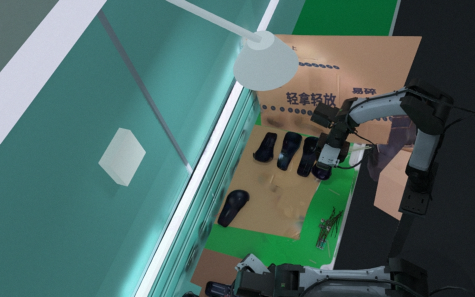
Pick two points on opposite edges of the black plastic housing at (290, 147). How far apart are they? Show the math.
Physical size ≈ 14.8 cm
Opposite edges: (283, 170), (295, 132)
Size in the image = √((295 - 283)² + (170 - 132)²) = 40 px
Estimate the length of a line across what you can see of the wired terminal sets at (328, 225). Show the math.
Physical size ≈ 15.4 cm
Opposite edges: (322, 250), (334, 206)
Size in the image = √((334 - 322)² + (250 - 206)²) = 46 px
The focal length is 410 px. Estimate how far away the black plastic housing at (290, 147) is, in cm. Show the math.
Distance = focal length · physical size / size in the image = 410 · 14.8 / 40 = 151.7 cm
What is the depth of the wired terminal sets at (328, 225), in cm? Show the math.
Distance = focal length · physical size / size in the image = 410 · 15.4 / 46 = 137.3 cm
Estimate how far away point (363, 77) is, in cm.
126.6
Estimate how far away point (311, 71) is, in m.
1.310
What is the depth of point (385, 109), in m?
1.093
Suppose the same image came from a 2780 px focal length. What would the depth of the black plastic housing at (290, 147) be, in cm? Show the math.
Distance = focal length · physical size / size in the image = 2780 · 14.8 / 40 = 1028.6 cm
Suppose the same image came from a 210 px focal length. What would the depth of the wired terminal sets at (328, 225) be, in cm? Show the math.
Distance = focal length · physical size / size in the image = 210 · 15.4 / 46 = 70.3 cm
